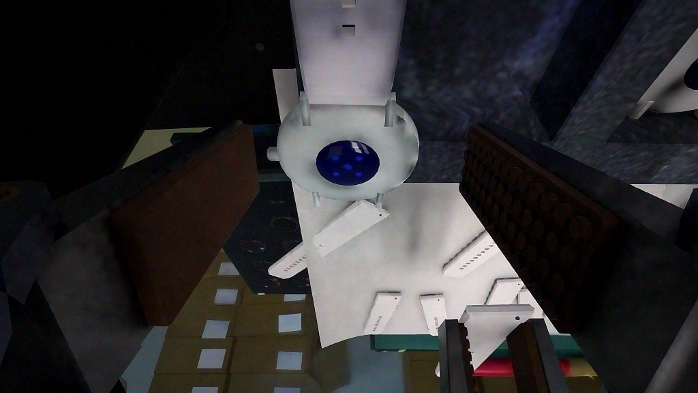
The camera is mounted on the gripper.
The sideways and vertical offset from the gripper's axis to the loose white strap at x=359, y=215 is 2 millimeters right and 60 millimeters down.
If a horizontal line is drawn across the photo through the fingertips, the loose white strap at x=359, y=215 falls below it.
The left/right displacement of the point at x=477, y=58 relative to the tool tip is 39 millimeters right.
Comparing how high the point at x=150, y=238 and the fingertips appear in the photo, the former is lower.
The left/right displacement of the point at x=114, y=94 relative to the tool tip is 186 millimeters left.
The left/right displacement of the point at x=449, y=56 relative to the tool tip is 30 millimeters right.
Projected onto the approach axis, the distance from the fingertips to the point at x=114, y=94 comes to 164 millimeters.
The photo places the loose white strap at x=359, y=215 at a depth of 191 millimeters.
